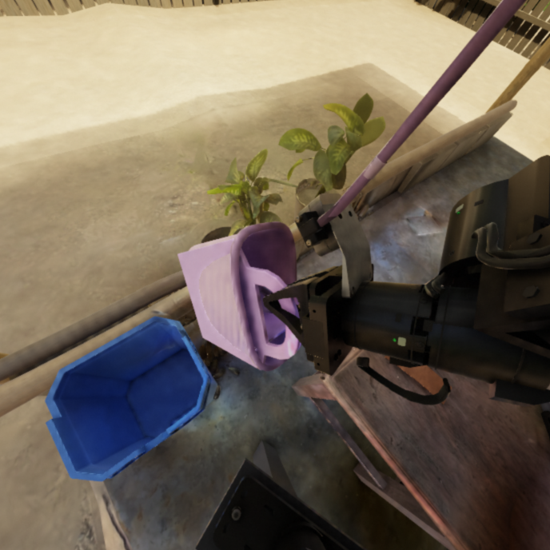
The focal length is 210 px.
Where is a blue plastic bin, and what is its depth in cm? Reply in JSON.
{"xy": [120, 413], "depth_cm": 65.6}
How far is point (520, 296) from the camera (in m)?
0.073
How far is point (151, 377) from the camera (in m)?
0.766
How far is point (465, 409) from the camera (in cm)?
36.5
